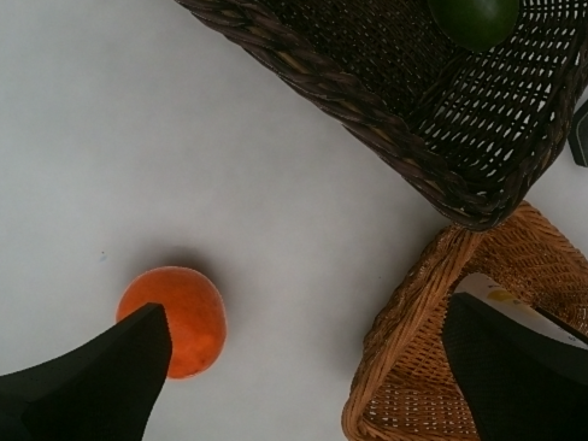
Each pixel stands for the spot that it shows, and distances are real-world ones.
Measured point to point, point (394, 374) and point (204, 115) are 0.245 m apart.
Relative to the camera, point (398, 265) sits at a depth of 0.269 m.
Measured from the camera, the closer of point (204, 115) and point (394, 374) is point (204, 115).
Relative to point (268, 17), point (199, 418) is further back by 0.171 m.
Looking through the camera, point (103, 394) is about 0.075 m away.
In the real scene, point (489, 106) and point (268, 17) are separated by 0.141 m, point to point.
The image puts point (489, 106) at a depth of 0.184 m.
